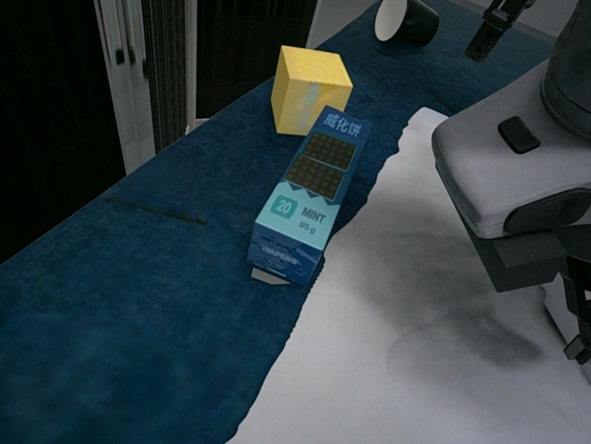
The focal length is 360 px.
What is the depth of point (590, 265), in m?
0.21
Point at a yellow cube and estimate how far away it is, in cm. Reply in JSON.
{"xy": [297, 86], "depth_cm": 37.8}
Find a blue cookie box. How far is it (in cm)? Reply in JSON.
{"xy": [279, 248], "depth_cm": 27.1}
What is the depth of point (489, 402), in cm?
26.2
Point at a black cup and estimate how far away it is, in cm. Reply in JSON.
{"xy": [421, 31], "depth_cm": 65.1}
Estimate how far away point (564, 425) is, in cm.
26.5
